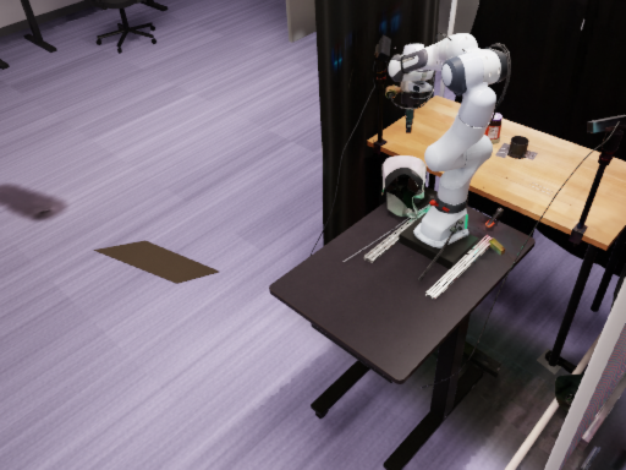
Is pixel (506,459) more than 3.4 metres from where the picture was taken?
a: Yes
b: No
b

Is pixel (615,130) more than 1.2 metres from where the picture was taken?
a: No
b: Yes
b

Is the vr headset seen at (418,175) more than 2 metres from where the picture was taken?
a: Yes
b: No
a

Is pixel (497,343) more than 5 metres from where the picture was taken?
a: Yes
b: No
b

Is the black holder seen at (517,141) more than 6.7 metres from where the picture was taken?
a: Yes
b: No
b

